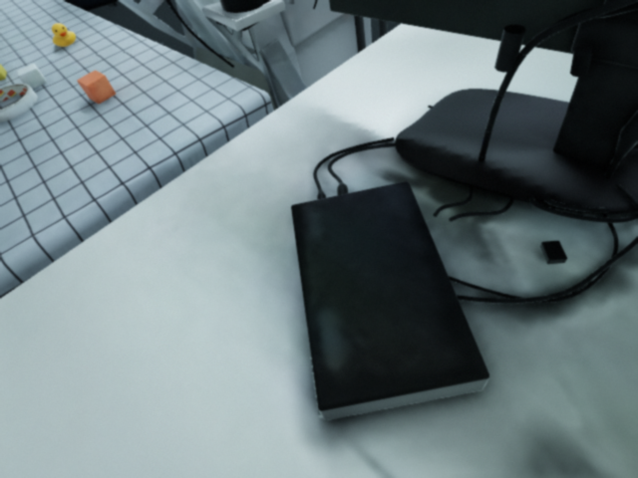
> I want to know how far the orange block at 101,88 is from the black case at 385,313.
They're about 60 cm apart.
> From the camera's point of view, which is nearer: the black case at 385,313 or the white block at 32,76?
Going with the black case.
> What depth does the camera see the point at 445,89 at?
The depth is 51 cm.
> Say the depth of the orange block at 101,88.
Depth: 64 cm.
